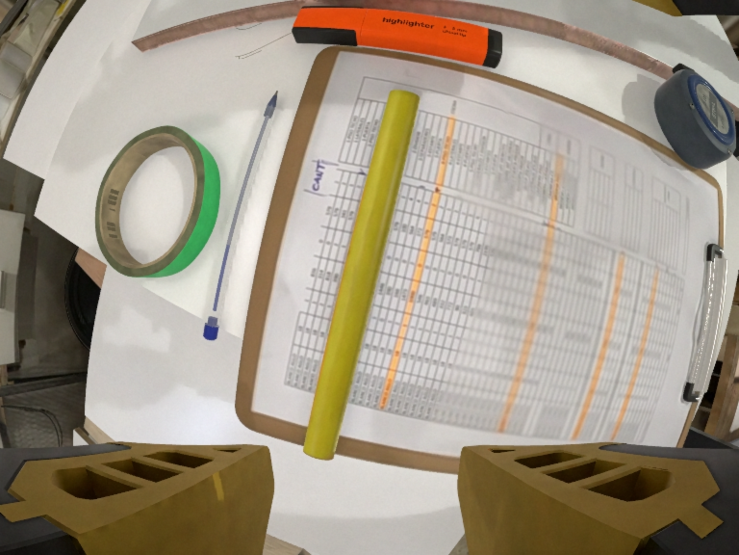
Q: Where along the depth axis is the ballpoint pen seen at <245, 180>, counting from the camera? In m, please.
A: 0.159 metres
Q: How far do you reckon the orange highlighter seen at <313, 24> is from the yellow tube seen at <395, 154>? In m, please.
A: 0.099 metres
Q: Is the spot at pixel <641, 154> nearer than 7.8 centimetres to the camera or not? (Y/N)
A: N
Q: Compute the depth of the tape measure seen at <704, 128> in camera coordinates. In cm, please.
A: 11.4 centimetres
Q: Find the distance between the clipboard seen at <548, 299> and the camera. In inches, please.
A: 6.1 inches
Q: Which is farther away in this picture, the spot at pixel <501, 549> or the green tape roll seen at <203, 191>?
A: the green tape roll seen at <203, 191>
